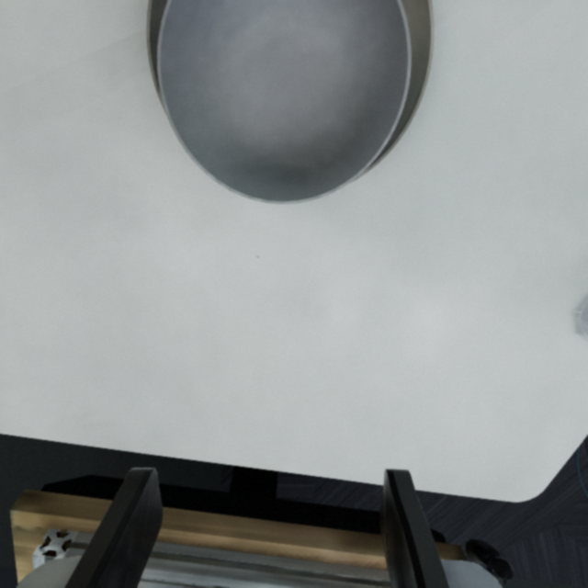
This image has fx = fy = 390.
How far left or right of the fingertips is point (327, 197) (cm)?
Approximately 4.1 cm to the right.
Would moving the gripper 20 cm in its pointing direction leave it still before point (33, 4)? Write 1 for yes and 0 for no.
1
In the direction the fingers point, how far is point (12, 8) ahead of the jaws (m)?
0.307 m or so.
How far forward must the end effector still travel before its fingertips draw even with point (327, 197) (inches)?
Something like 12.0 in.
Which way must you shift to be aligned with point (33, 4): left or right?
Confirmed: left.
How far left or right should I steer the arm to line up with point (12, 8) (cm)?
Just about 23.6 cm to the left.
